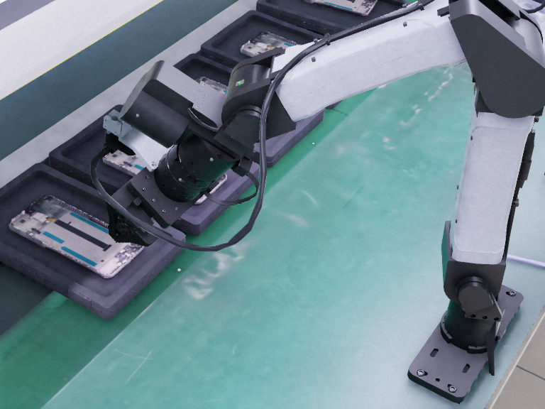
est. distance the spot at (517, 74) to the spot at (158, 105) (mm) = 346
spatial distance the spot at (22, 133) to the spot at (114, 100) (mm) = 155
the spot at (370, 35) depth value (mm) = 894
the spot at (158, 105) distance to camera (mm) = 957
